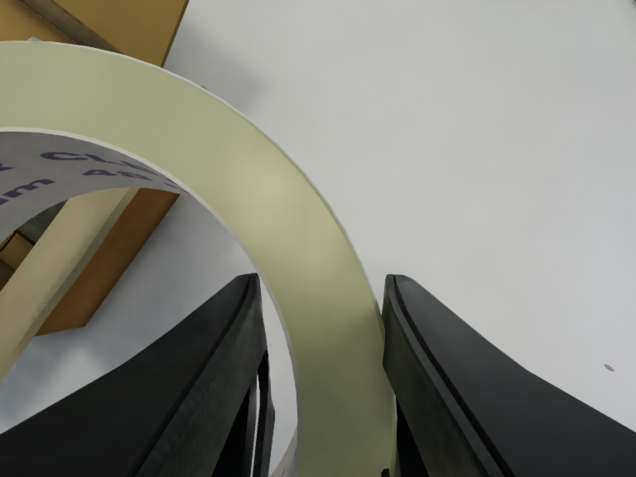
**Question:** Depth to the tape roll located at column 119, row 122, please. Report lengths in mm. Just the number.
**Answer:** 73

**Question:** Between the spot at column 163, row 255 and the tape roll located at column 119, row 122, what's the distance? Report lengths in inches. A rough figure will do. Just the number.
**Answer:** 10

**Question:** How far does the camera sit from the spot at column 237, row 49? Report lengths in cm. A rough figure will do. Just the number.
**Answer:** 34

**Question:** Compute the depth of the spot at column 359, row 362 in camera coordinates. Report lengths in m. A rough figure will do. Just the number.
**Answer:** 0.07

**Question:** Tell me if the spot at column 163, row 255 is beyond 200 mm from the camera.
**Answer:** Yes.

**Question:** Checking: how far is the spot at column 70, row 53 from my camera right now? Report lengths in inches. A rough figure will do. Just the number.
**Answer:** 3

